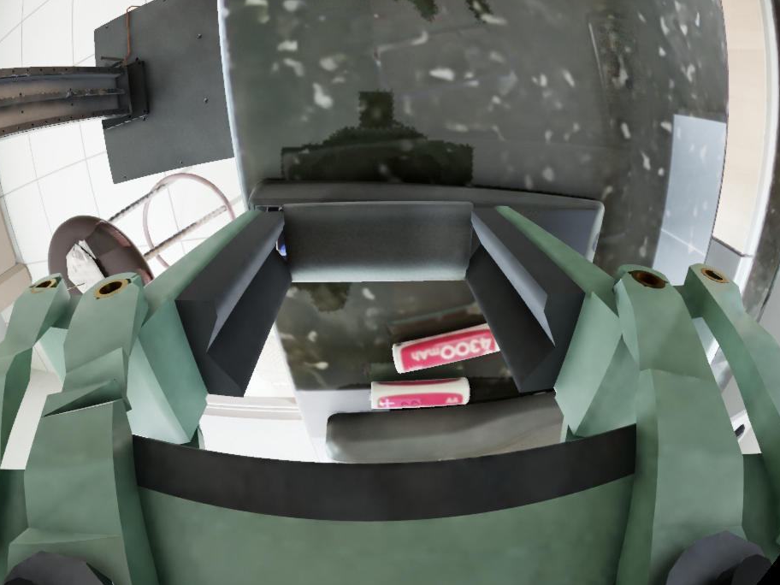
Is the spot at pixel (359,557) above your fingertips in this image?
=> No.
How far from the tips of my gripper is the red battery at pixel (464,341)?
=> 7.4 centimeters in a straight line.
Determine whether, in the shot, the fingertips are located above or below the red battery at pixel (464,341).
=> The fingertips appear above the red battery at pixel (464,341) in the shot.
